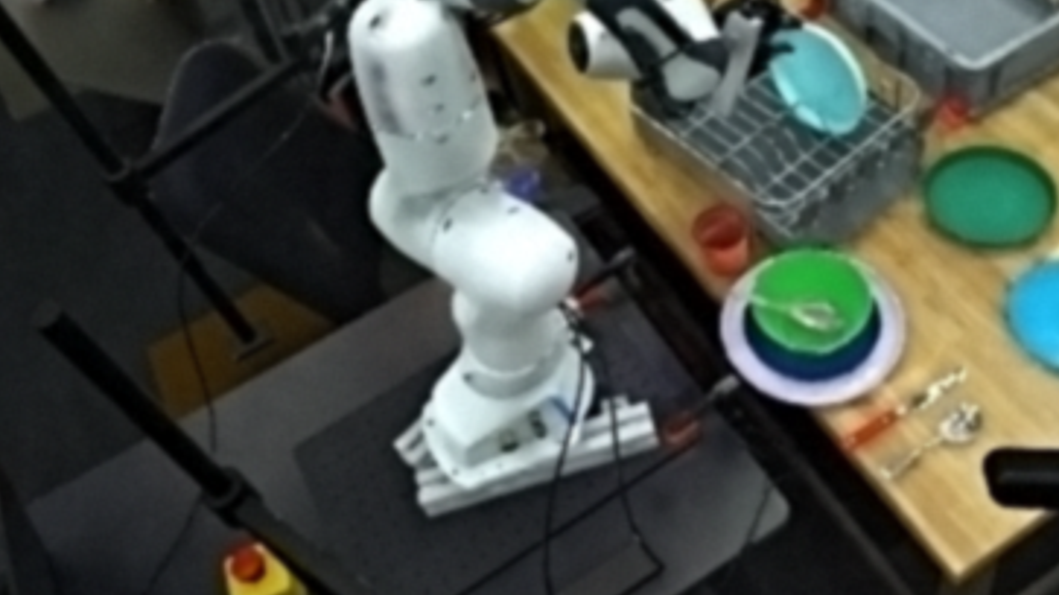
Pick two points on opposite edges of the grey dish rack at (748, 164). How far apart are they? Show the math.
Physical size ≈ 36.0 cm
Edges: (694, 180), (935, 111)
Apparent size = √((935 - 694)² + (180 - 111)²) = 251 px
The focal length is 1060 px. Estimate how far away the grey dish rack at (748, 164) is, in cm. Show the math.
Depth = focal length · physical size / apparent size = 1060 · 36.0 / 251 = 152.0 cm
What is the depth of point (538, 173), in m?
1.982
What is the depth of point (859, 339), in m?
1.433
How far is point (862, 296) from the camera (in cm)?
141.8
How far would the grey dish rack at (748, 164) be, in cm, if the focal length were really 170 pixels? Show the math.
Depth = focal length · physical size / apparent size = 170 · 36.0 / 251 = 24.4 cm
